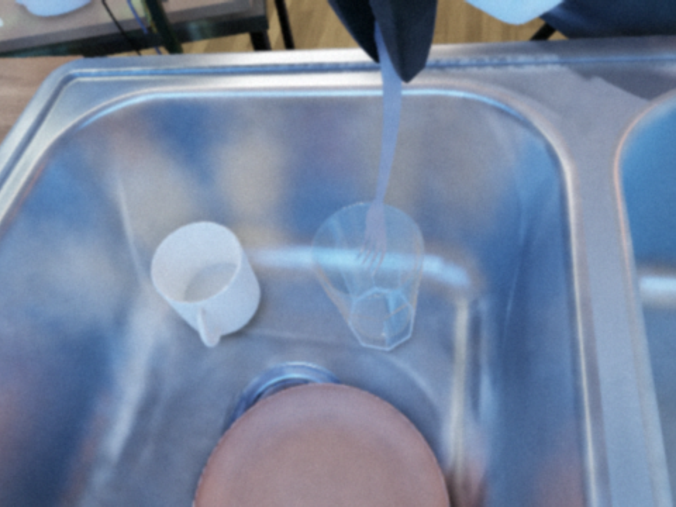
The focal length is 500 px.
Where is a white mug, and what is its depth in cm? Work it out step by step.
Pixel: (190, 282)
Edge pixels: (170, 235), (248, 320)
Size in the image = √((248 - 170)² + (320 - 235)²) = 115 px
Actual size ≈ 10.8 cm
Distance = focal length × actual size / size in the image = 500 × 10.8 / 115 = 47.0 cm
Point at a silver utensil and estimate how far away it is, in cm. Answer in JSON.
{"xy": [392, 102], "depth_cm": 26.1}
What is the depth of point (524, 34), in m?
1.748
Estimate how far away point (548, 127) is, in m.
0.302
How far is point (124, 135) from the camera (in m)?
0.418
